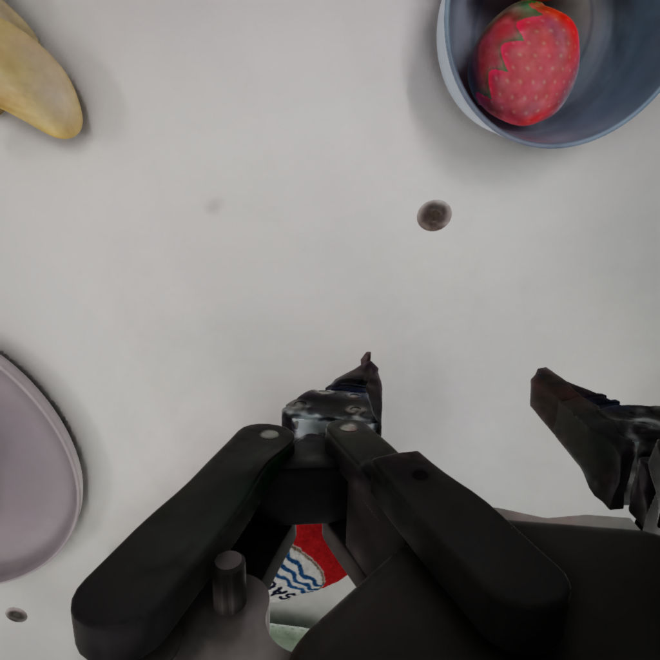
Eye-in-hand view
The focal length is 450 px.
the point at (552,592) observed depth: 0.053 m
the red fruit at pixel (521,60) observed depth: 0.206 m
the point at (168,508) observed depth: 0.075 m
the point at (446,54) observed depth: 0.204 m
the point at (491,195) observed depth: 0.277 m
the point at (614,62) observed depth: 0.241 m
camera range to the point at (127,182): 0.276 m
